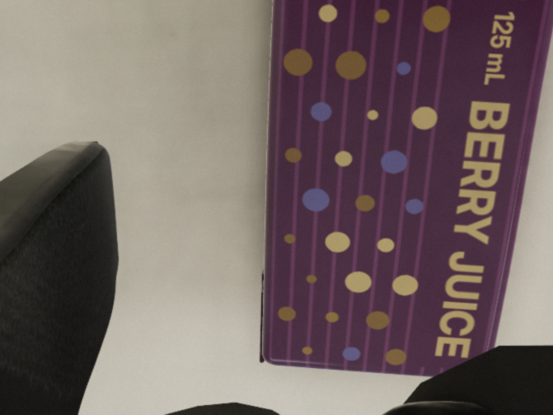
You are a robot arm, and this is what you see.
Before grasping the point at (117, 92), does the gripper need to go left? yep
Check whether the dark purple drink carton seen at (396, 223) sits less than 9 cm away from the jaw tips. yep
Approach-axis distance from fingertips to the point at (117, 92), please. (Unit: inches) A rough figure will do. 3 in
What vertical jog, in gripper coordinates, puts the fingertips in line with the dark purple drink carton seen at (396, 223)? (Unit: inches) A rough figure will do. 1 in down
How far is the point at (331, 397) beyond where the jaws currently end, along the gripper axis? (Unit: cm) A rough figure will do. 7 cm
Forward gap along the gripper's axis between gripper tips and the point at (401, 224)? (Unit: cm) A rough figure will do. 4 cm
